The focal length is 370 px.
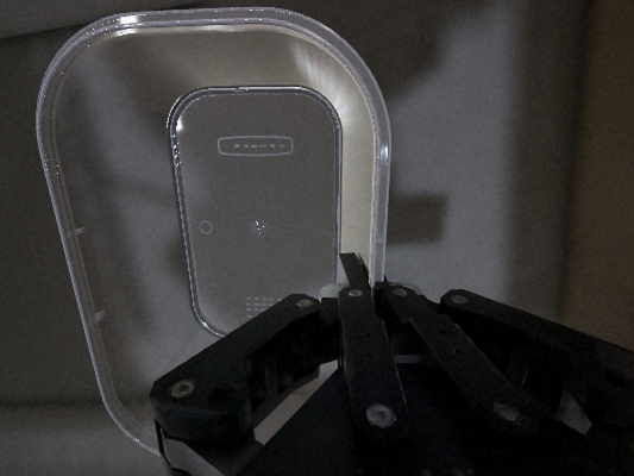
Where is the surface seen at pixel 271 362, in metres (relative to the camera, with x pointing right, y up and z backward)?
(-0.013, -0.036, -0.107)

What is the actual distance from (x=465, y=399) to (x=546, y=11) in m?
0.191

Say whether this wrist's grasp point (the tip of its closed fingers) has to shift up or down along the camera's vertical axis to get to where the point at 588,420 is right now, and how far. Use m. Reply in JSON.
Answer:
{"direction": "down", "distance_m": 0.027}

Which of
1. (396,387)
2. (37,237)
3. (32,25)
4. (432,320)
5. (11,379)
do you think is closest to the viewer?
(396,387)

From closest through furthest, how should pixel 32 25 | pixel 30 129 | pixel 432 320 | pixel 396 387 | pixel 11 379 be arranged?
pixel 396 387 < pixel 432 320 < pixel 32 25 < pixel 30 129 < pixel 11 379

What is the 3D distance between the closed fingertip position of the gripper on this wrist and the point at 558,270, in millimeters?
132

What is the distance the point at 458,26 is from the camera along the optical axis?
18.5 cm

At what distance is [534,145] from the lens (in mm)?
201

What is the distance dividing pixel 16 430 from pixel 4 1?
0.275m

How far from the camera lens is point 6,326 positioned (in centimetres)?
26.0

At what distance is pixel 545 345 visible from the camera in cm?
10.5

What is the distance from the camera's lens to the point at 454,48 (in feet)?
0.616

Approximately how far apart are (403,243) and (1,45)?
0.252 metres

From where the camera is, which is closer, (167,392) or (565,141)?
(167,392)

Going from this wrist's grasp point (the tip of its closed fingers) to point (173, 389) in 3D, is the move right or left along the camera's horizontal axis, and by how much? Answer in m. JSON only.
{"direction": "left", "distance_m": 0.051}

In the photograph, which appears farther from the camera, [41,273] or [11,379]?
[11,379]

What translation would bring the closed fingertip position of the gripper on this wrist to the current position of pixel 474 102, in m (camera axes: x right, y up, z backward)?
(0.064, 0.086, -0.020)

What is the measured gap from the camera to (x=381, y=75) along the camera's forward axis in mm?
194

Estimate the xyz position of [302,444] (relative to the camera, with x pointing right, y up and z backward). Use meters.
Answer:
(-0.003, -0.042, -0.076)

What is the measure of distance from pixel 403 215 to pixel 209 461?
0.168 m

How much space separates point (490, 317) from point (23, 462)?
11.57 inches

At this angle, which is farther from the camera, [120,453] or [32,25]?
[120,453]

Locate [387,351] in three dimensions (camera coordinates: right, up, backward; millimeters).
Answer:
(17, -28, -92)

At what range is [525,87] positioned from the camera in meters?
0.192

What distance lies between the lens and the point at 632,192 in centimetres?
16.4

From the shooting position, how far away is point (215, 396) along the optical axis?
0.086m

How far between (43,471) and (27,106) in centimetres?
22.1
